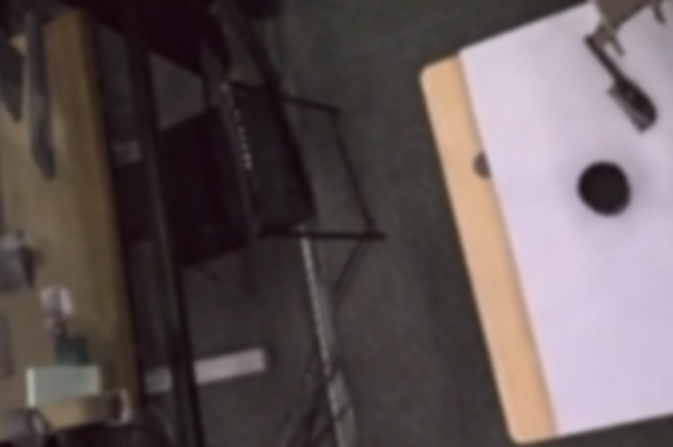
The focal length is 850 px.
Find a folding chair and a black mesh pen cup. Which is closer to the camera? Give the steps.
Folding chair: pixel (227, 193), depth ≈ 218.8 cm
Black mesh pen cup: pixel (600, 196), depth ≈ 161.6 cm
Compare the depths: 161.6 < 218.8
Answer: black mesh pen cup
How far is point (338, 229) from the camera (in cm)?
251.3
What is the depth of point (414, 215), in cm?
242.8
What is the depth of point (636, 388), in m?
1.55
